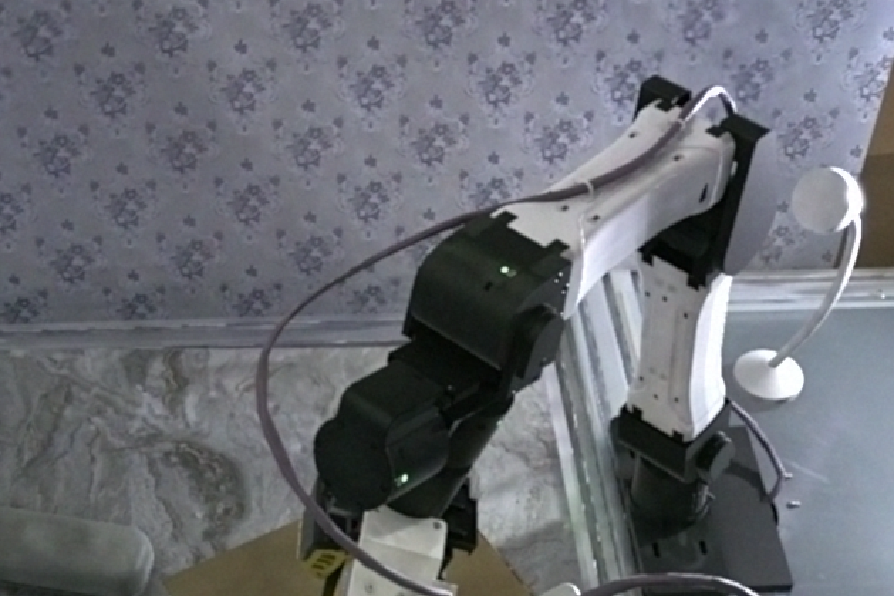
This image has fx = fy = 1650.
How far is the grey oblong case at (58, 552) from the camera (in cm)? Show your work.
Real span ≈ 6.4 cm
Edges: (52, 591), (64, 516)
Apparent span = √((64 - 52)² + (591 - 516)²) = 76 px
Distance from the camera = focal length · real span / apparent span = 1650 · 6.4 / 76 = 138.9 cm
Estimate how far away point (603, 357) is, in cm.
157.4
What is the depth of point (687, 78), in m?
1.499
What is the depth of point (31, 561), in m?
1.353
